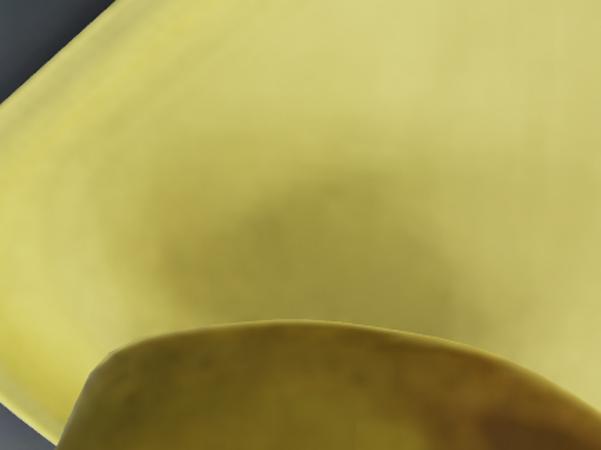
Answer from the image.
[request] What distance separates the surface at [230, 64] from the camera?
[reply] 0.145m
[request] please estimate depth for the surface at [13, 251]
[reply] 0.157m
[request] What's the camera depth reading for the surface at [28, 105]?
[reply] 0.135m
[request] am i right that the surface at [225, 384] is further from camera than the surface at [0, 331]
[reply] no
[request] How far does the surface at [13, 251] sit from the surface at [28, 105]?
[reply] 0.029m
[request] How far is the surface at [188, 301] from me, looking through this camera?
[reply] 0.166m
